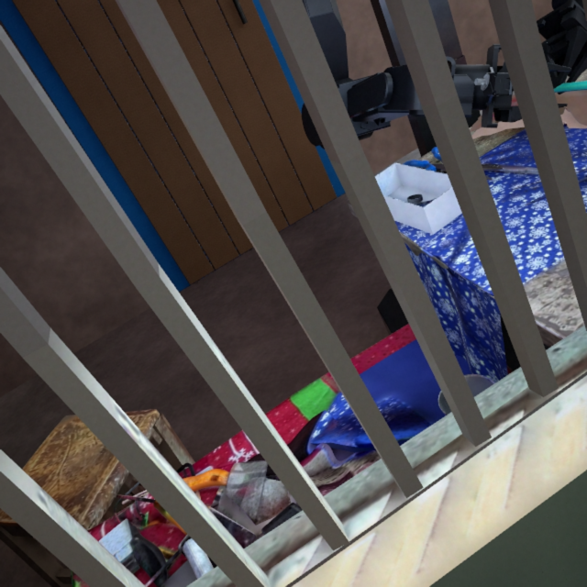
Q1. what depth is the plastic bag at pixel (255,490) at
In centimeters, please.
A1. It's about 93.2 cm away.

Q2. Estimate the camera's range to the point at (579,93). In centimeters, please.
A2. 110.3 cm from the camera.

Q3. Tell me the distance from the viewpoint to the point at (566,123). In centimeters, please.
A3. Maybe 105.7 cm.

